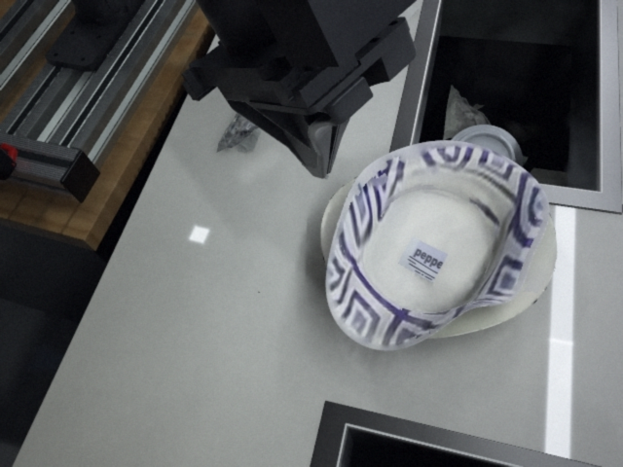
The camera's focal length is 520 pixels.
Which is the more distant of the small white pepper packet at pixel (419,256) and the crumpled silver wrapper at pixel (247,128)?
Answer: The crumpled silver wrapper is further away.
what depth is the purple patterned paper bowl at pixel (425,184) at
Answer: Close to 389mm.
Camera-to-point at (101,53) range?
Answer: Somewhere near 644mm.
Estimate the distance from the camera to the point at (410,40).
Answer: Depth: 216mm.
